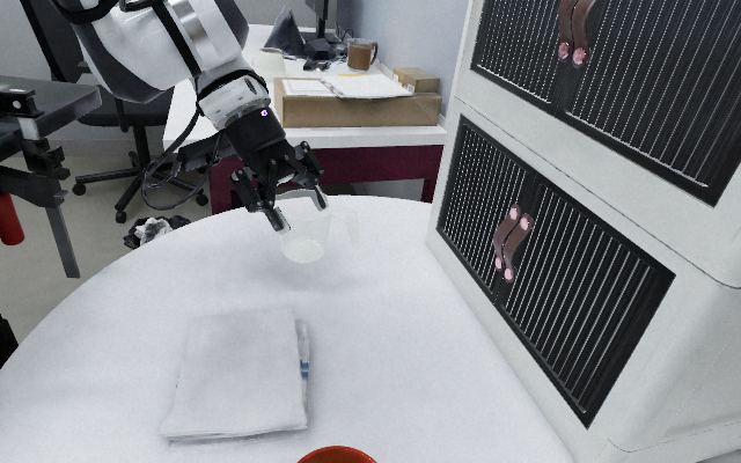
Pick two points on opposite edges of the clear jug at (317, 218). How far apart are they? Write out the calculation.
Real size: about 9.7 cm
Edge pixels: (312, 189), (323, 254)
Size in pixels = sqrt((323 - 312)^2 + (254 - 189)^2) = 66 px
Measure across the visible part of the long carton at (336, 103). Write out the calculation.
Real size: about 45.9 cm
Edge pixels: (274, 103), (441, 103)
Size in pixels = 441 - 274 = 167 px
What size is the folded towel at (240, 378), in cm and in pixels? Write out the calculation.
Real size: about 14.8 cm
Edge pixels: (176, 387), (309, 369)
Size in pixels = sqrt((309 - 176)^2 + (387 - 369)^2) = 134 px
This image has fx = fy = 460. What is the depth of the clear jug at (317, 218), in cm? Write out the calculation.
Depth = focal length * real size / size in pixels = 460 * 9.7 / 66 = 67.6 cm
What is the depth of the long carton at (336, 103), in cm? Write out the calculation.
Depth = focal length * real size / size in pixels = 460 * 45.9 / 167 = 126.4 cm
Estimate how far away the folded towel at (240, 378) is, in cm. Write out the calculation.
Depth = focal length * real size / size in pixels = 460 * 14.8 / 134 = 50.8 cm
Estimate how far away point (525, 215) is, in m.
0.551
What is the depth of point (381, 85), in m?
1.307
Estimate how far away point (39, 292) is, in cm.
167.8
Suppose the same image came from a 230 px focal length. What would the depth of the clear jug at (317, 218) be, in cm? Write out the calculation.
Depth = focal length * real size / size in pixels = 230 * 9.7 / 66 = 33.8 cm
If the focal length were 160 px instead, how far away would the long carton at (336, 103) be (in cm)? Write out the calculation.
Depth = focal length * real size / size in pixels = 160 * 45.9 / 167 = 44.0 cm
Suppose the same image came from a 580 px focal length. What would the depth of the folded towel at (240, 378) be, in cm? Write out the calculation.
Depth = focal length * real size / size in pixels = 580 * 14.8 / 134 = 64.1 cm
